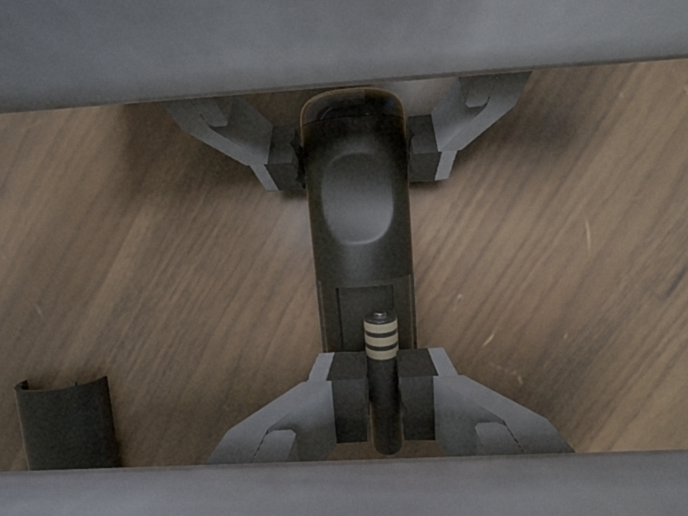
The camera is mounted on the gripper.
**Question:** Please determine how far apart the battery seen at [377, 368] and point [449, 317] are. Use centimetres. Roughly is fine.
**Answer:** 6 centimetres

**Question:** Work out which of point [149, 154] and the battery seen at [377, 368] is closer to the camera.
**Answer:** the battery seen at [377, 368]

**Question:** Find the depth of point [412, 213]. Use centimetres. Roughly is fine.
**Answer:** 12 centimetres

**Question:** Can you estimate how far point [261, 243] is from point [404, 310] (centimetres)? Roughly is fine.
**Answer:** 7 centimetres

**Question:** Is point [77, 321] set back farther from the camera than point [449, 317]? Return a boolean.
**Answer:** true

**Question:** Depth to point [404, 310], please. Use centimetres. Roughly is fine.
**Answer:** 11 centimetres

